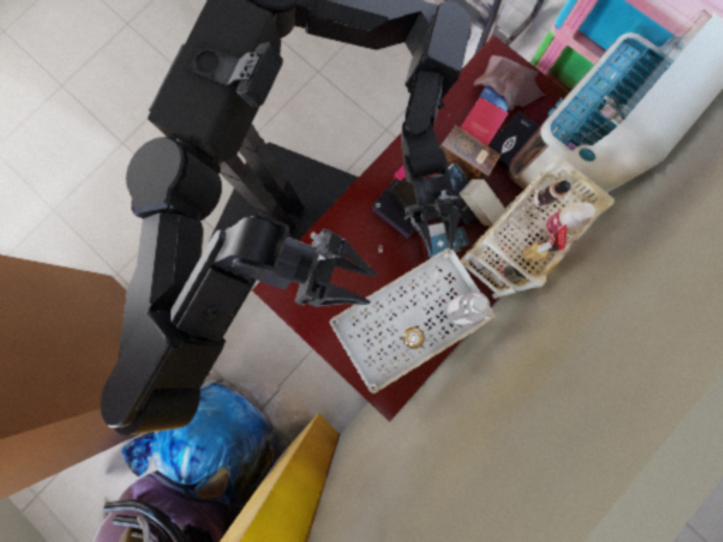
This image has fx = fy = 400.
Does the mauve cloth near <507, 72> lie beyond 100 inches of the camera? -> no
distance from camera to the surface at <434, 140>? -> approximately 29.6 inches
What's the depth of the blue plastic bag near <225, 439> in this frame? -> approximately 60.2 inches
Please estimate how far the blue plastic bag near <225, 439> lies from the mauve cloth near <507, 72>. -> approximately 64.5 inches
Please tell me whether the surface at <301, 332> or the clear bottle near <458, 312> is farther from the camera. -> the surface at <301, 332>
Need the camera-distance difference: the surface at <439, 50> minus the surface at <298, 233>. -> approximately -41.1 inches
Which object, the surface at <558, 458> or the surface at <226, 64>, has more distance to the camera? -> the surface at <226, 64>
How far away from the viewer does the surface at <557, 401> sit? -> approximately 20.3 inches
